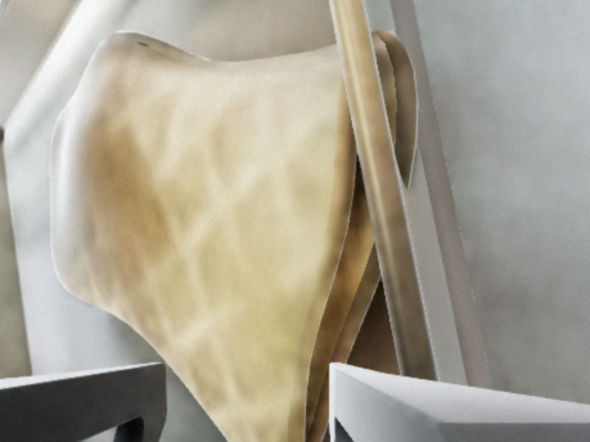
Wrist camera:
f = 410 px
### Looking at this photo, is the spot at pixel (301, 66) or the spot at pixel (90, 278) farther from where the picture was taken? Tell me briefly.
That's the spot at pixel (90, 278).

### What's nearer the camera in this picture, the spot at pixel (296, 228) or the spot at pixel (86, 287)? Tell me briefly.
The closer one is the spot at pixel (296, 228).

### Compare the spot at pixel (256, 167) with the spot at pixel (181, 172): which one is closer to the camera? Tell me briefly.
The spot at pixel (256, 167), I think.

